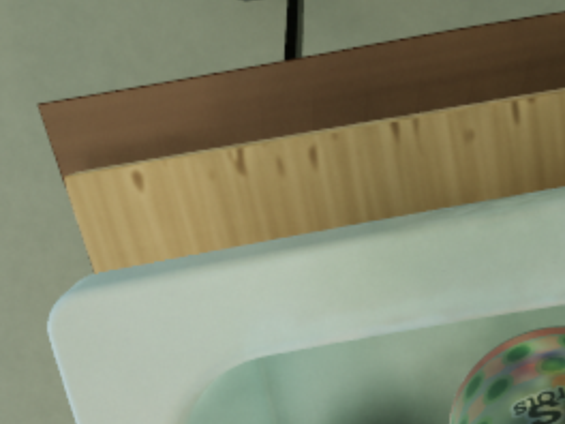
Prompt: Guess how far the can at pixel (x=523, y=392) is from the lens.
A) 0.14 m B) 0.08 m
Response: A

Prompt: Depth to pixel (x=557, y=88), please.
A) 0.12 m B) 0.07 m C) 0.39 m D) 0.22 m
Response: D

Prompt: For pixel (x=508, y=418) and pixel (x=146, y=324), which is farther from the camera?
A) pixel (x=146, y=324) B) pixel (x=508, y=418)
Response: A

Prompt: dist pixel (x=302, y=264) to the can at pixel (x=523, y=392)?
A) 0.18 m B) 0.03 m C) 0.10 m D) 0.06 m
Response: D

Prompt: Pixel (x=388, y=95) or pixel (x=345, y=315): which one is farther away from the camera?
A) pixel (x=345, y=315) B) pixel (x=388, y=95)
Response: B

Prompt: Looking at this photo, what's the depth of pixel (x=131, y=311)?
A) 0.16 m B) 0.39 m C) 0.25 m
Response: A

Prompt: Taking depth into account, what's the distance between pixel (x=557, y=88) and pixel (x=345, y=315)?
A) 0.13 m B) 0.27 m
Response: A

